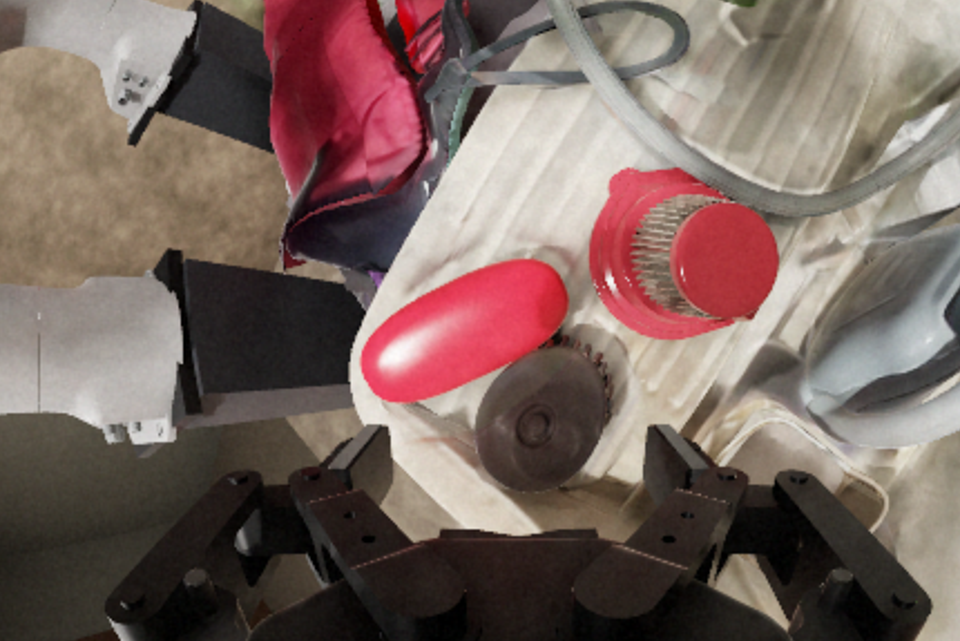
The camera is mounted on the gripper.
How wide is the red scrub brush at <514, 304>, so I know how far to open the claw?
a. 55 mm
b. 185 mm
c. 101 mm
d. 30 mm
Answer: a
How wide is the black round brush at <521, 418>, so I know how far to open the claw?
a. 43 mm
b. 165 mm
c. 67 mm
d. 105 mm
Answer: c
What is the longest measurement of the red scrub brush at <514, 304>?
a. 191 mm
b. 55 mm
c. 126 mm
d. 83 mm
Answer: c
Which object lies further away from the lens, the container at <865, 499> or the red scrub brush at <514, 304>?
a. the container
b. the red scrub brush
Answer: a
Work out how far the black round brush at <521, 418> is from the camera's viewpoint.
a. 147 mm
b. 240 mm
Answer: b
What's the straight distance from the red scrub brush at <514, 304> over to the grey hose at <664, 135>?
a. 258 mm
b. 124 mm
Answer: b
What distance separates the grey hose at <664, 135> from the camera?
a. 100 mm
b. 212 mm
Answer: b
